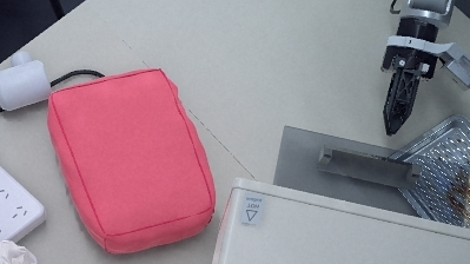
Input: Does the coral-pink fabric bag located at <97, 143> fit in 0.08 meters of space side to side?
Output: Nope
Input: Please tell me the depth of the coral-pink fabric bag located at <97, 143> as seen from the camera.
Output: 0.983 meters
